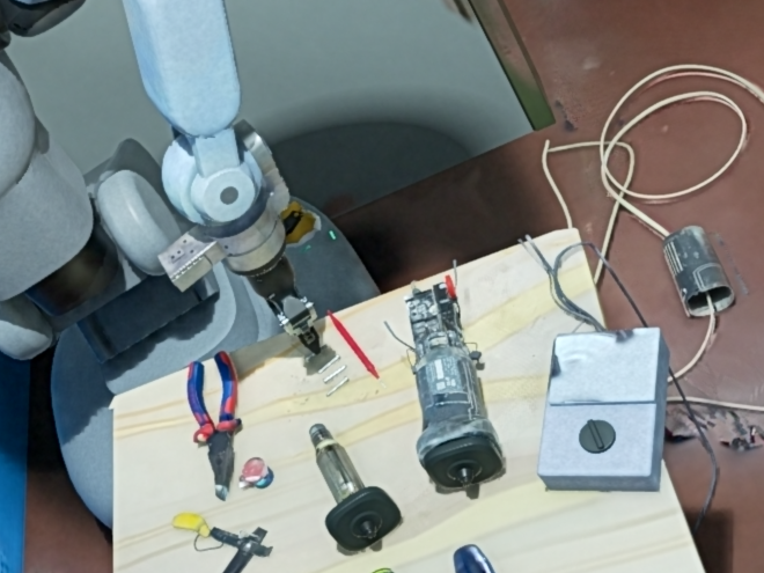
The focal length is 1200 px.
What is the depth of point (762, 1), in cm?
197.9
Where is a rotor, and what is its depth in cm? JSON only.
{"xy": [351, 513], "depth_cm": 118.7}
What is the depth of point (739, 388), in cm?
164.8
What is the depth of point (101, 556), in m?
2.07
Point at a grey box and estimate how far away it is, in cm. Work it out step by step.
Location: (575, 450)
Endpoints: (597, 490), (609, 331)
Size in the image = √((609 − 597)² + (490 − 331)²) = 159 px
Real size ≈ 15.6 cm
Depth = focal length × real size / size in the image = 1200 × 15.6 / 159 = 117.7 cm
